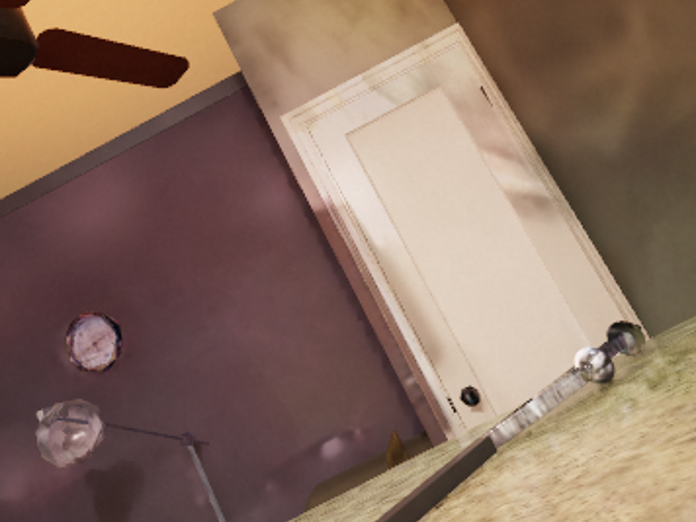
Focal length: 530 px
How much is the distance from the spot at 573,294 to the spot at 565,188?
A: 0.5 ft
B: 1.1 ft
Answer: B
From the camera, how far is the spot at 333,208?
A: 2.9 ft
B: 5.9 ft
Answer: B
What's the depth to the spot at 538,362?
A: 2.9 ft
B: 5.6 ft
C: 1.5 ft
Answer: B
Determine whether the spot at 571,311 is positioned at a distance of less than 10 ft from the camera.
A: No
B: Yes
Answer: B
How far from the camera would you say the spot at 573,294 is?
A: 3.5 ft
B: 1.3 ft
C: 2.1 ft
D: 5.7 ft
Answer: D
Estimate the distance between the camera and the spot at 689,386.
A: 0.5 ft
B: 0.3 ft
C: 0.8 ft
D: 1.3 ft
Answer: D
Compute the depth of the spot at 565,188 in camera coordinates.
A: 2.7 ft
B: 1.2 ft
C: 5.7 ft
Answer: C
